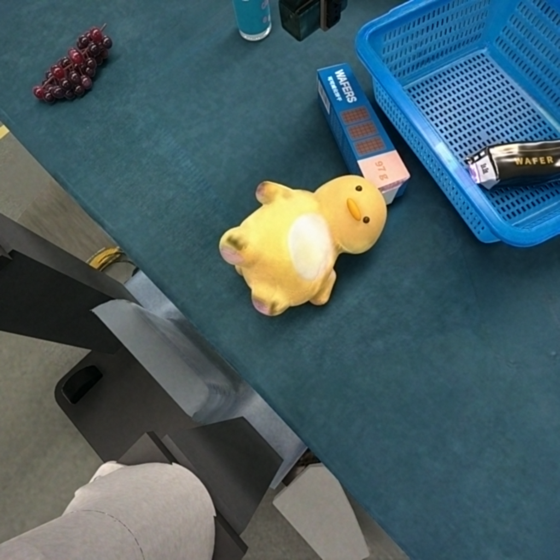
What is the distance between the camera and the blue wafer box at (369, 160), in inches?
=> 19.4 inches.
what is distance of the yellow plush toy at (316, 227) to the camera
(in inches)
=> 16.6 inches.
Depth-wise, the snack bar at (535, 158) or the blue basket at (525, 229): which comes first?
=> The blue basket.
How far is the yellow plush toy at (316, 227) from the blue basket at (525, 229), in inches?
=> 8.4 inches.
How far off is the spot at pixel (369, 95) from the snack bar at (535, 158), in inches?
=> 9.7 inches.
